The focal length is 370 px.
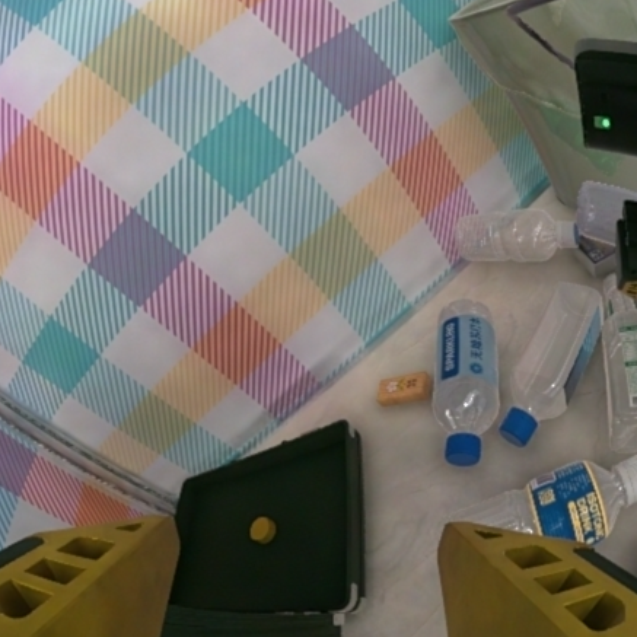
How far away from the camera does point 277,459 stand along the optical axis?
1.464 ft

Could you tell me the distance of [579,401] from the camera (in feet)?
0.896

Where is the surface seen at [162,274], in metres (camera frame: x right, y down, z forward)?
(-0.185, -0.057, 0.416)

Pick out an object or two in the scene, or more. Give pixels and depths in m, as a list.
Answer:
- black case (239,598): 0.326 m

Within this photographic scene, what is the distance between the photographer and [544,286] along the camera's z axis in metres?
0.382

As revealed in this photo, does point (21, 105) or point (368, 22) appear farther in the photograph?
point (368, 22)

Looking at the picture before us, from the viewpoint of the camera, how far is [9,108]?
0.271m

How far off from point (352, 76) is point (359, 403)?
406 mm

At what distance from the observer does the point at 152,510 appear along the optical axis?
1.672 feet

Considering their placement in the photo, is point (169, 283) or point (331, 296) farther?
point (331, 296)

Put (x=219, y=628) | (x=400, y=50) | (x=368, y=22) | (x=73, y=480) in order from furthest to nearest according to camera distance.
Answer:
(x=73, y=480) > (x=400, y=50) > (x=368, y=22) > (x=219, y=628)

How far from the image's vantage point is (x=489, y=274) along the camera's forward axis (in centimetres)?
45.3

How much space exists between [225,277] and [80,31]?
1.188 feet

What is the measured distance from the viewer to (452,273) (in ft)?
1.767

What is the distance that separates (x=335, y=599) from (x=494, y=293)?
0.384 metres

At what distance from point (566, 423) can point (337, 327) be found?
12.73 inches

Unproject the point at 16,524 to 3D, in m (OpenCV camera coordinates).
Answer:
(-0.362, 0.238, 0.286)

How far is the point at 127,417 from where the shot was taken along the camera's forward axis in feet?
1.538
